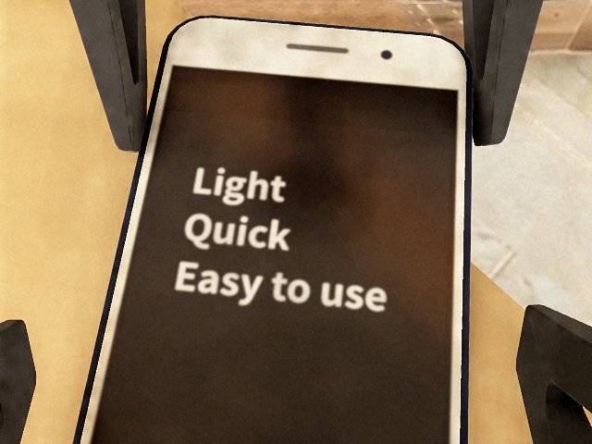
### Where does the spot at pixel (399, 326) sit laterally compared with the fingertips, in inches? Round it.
1 inch right.

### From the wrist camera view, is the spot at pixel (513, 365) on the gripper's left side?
Nope.

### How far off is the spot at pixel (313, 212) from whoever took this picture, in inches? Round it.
Approx. 6 inches.

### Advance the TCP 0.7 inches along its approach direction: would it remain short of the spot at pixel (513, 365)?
Yep.

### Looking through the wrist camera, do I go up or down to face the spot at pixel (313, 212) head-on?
Up.

